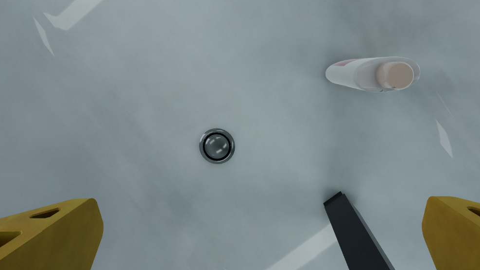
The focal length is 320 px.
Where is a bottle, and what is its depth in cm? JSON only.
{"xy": [365, 73], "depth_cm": 36.3}
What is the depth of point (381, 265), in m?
0.351
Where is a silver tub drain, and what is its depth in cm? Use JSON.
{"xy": [213, 145], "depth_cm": 56.9}
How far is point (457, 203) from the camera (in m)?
0.080
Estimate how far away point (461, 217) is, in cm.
7.4
